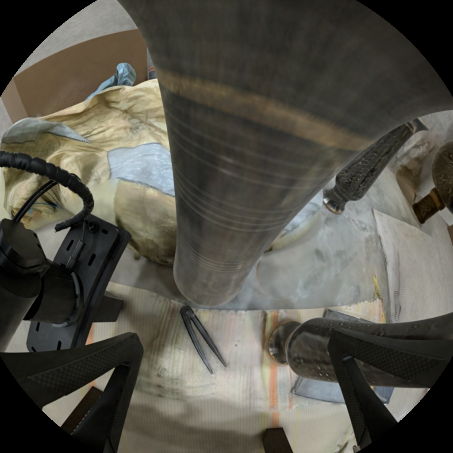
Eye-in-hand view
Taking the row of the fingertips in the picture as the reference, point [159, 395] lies below it.
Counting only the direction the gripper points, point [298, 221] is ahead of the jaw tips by 248 mm.
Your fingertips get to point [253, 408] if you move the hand 42 mm to the right, 277 mm down and 107 mm forward.
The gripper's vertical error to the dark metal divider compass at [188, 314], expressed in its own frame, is 105 mm down.
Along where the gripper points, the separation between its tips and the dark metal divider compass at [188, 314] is 190 mm.
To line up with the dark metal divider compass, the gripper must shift left.
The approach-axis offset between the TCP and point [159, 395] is 102 mm.
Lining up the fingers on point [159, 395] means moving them 117 mm to the left and 237 mm down.
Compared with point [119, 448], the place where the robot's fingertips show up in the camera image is higher.
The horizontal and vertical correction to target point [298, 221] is 126 mm to the right and 44 mm up.
